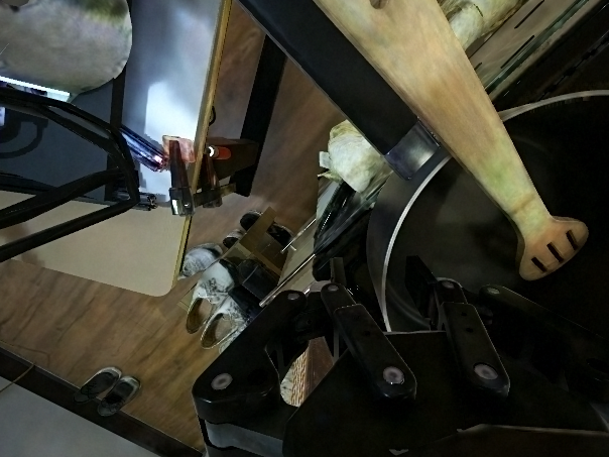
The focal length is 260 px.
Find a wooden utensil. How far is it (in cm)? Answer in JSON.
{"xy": [449, 91], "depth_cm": 10.3}
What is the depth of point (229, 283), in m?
0.721
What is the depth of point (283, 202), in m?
1.143
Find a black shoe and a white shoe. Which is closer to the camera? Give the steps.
Black shoe: pixel (119, 391), depth: about 138.1 cm
White shoe: pixel (221, 321), depth: about 77.6 cm
Depths: 77.6 < 138.1
Answer: white shoe
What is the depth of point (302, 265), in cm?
53.7
